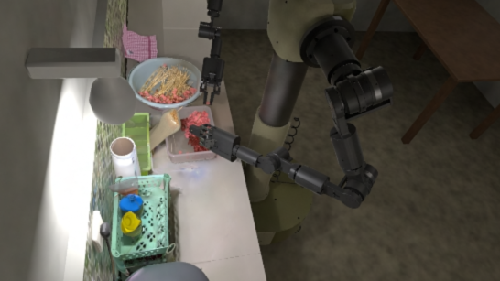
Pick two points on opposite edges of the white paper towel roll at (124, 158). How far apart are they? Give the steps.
True size ≈ 14.0 cm
Edge pixels: (120, 137), (128, 176)
Size in pixels = √((128 - 120)² + (176 - 137)²) = 40 px
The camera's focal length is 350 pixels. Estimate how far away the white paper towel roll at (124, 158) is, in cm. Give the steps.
Depth = focal length × true size / size in pixels = 350 × 14.0 / 40 = 122.5 cm
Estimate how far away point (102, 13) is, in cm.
129.7
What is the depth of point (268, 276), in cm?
204.4
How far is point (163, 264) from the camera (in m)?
1.07
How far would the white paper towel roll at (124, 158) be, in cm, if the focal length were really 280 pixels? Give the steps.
Depth = focal length × true size / size in pixels = 280 × 14.0 / 40 = 98.0 cm
